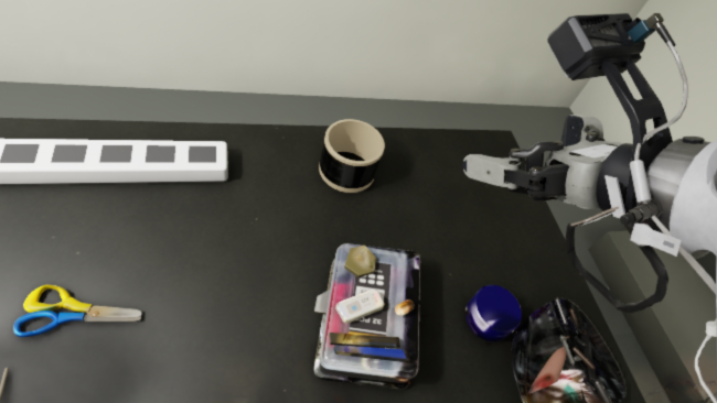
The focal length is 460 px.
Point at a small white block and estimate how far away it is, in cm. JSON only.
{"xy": [374, 303], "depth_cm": 54.9}
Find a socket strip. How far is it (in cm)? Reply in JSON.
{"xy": [115, 160], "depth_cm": 61.0}
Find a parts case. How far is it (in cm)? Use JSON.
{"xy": [403, 278], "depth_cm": 59.3}
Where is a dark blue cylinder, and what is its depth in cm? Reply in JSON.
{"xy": [485, 319], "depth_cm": 60.3}
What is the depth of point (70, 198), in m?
0.595
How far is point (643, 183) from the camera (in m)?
0.298
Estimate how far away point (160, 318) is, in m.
0.535
